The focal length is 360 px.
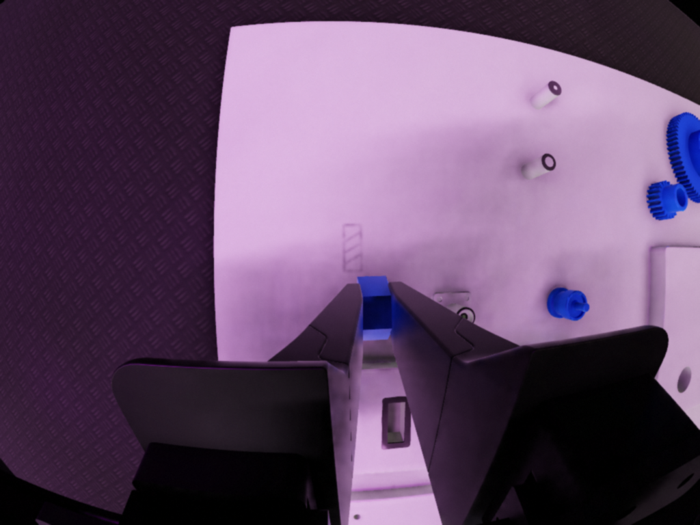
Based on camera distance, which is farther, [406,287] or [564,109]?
[564,109]

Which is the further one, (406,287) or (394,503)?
(394,503)

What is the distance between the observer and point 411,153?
0.149m

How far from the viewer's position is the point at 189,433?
0.132 feet

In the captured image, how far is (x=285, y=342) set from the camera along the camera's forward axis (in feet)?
0.477

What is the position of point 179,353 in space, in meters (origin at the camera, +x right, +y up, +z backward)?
(-0.079, -0.042, -0.149)

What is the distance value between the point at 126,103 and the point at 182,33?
0.157 feet

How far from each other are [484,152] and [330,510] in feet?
0.497

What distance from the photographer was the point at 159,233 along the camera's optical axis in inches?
5.87

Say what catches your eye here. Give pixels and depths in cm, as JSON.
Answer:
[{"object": "blue short cylinder", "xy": [574, 299], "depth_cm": 13.9}]

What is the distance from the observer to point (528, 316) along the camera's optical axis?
15.2 cm

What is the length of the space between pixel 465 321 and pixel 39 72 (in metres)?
0.268

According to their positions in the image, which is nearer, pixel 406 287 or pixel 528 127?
pixel 406 287

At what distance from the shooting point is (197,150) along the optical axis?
0.493ft

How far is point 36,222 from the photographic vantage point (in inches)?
5.68

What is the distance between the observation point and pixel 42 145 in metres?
0.145

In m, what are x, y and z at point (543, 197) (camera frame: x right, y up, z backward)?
(0.092, 0.031, -0.153)
